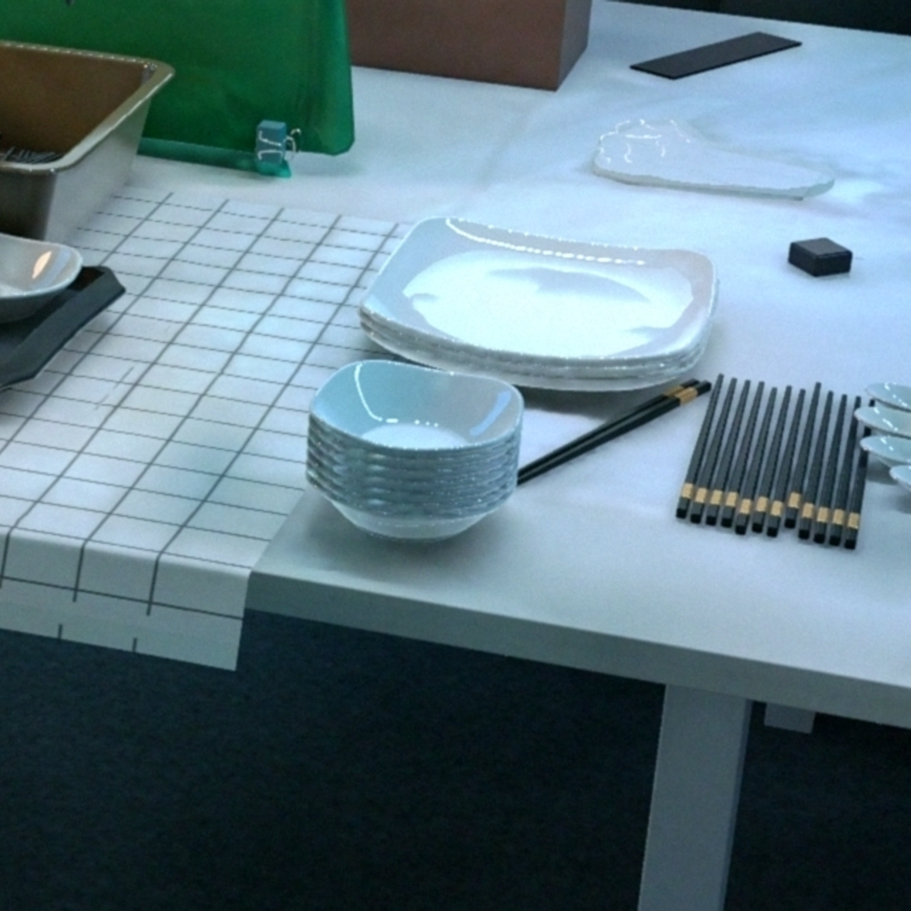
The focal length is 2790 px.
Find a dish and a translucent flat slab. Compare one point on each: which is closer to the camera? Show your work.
Dish: at (355, 409), depth ≈ 173.6 cm
Translucent flat slab: at (636, 151), depth ≈ 237.7 cm
Depths: 173.6 < 237.7
Closer to the camera: dish
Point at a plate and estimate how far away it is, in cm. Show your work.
Location: (656, 319)
Edges: (375, 274), (710, 320)
Span in the image = √((710 - 375)² + (320 - 274)²) = 338 px
True span ≈ 24.1 cm
Depth = focal length · true span / span in the image = 2790 · 24.1 / 338 = 198.9 cm
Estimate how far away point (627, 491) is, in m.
1.78
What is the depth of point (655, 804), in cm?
174.3
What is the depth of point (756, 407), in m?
1.90
